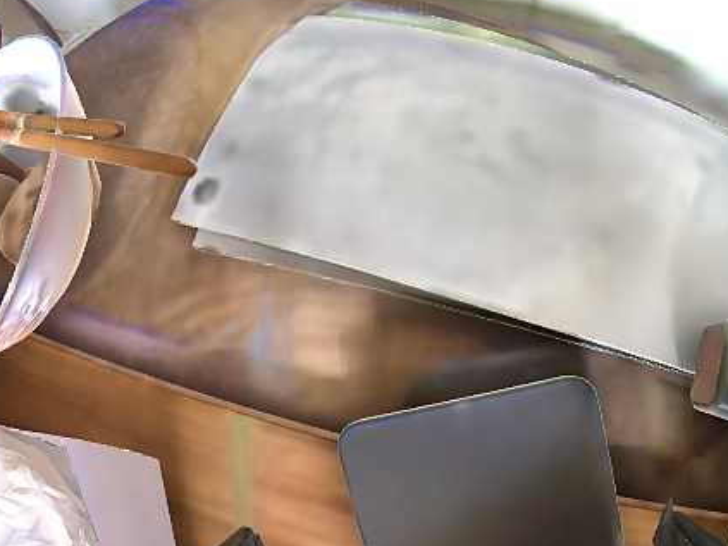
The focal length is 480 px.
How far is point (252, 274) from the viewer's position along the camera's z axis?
170 mm

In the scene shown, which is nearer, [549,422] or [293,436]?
[549,422]

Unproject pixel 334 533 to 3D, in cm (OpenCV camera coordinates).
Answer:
(-1.2, 8.0, 13.4)

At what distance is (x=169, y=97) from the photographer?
0.197 m

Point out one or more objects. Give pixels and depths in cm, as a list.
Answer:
- wooden chopstick (21, 136): 12.8 cm
- cleaver (413, 150): 15.7 cm
- white bowl (47, 241): 13.0 cm

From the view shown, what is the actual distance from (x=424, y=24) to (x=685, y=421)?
180mm

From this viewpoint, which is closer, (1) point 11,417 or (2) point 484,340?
(2) point 484,340

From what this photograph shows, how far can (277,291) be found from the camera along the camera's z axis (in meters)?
0.166

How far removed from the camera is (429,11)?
0.180 metres

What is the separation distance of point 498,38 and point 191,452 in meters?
0.188

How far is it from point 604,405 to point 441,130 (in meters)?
0.108

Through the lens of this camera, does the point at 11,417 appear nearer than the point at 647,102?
No

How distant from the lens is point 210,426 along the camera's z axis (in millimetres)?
149

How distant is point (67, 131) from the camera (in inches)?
4.89

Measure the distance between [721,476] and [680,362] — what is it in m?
0.052

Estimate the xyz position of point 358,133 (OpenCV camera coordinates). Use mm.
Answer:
(-3, -49, 163)

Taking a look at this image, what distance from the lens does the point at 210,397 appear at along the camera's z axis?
0.161 meters

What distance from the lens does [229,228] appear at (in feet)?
0.551
